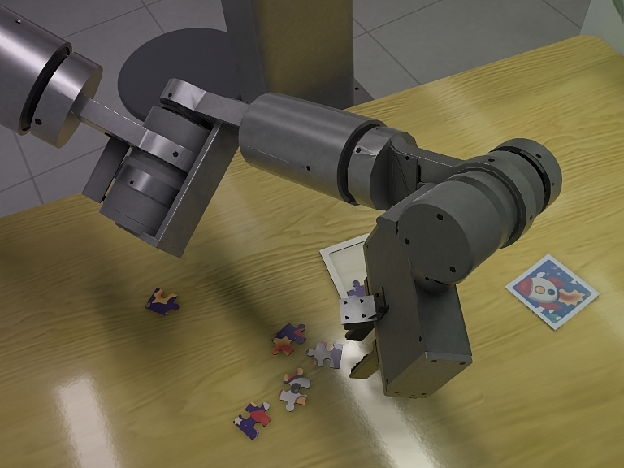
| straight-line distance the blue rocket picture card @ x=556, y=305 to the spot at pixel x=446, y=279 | 0.409 meters |
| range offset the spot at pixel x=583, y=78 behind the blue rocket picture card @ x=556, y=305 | 0.210 meters |
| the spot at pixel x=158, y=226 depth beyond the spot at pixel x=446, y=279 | 0.188 meters |
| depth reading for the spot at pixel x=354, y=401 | 0.699 meters |
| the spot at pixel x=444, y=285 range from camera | 0.536 meters |
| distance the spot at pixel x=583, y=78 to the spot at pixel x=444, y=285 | 0.587 meters |
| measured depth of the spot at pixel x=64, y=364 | 0.749 meters |
